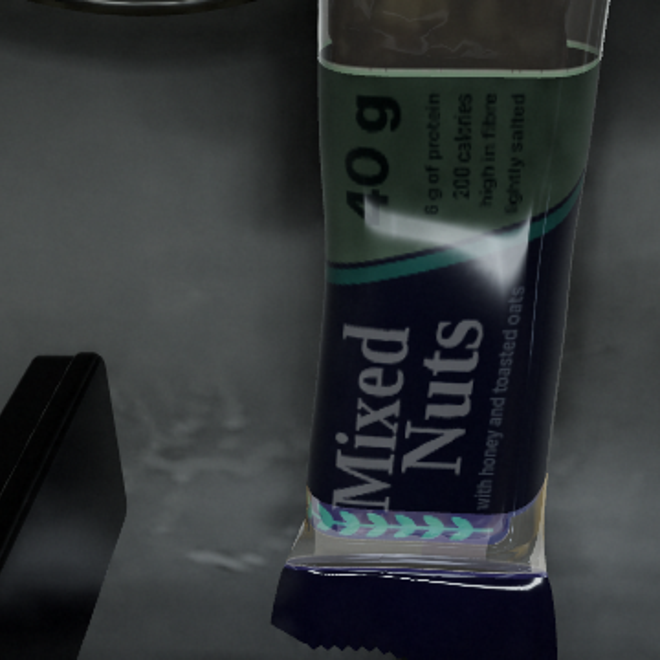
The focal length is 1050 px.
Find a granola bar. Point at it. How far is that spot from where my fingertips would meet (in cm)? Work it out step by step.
Where the fingertips would meet: at (396, 406), depth ≈ 11.9 cm
Granola bar: at (422, 292), depth ≈ 13.2 cm
Forward = object depth - fingertip depth = 13.2 - 11.9 = 1.3 cm
Right of the fingertips ≈ 0.3 cm
Down from the fingertips ≈ -1.3 cm
Distance = √(forward² + right² + down²) = √(1.3² + 0.3² + (-1.3)²) = 1.9 cm
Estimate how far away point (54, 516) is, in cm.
9.3
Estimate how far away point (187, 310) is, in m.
0.156
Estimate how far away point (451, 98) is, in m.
0.123
